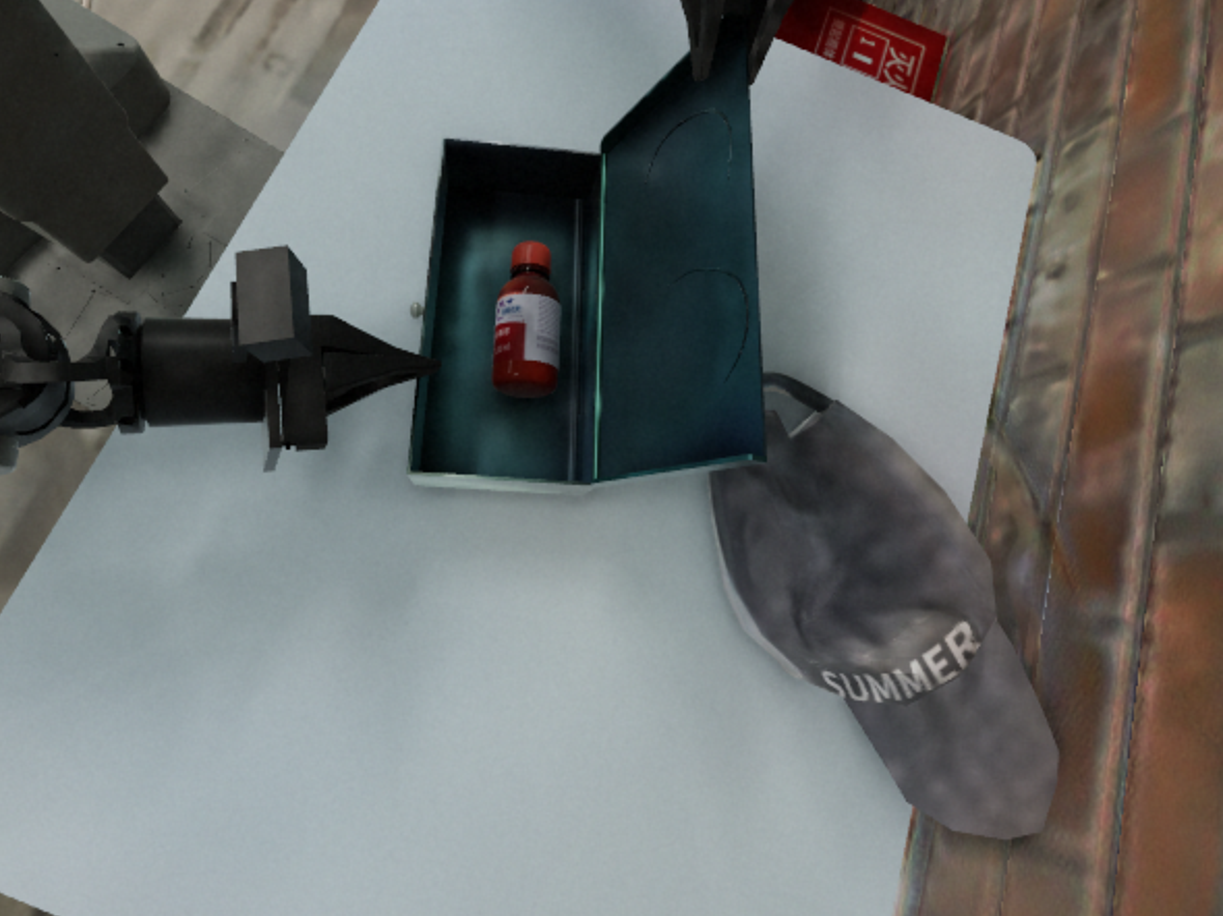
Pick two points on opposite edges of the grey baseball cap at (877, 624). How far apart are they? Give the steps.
Real span ~ 13.7 cm
Edge pixels: (814, 685), (973, 534)
Span in the image = sqrt((973 - 814)**2 + (685 - 534)**2) = 219 px
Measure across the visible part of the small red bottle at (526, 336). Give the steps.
Real span ~ 9.7 cm
Edge pixels: (524, 397), (529, 263)
Span in the image = sqrt((529 - 524)**2 + (397 - 263)**2) = 134 px
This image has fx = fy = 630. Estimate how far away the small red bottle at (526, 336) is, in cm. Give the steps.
Depth = focal length * real span / span in the image = 630 * 9.7 / 134 = 45.6 cm
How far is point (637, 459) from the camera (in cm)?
36.2
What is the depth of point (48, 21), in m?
0.644
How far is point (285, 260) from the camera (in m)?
0.267
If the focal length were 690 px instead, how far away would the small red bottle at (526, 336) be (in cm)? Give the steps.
Depth = focal length * real span / span in the image = 690 * 9.7 / 134 = 49.9 cm
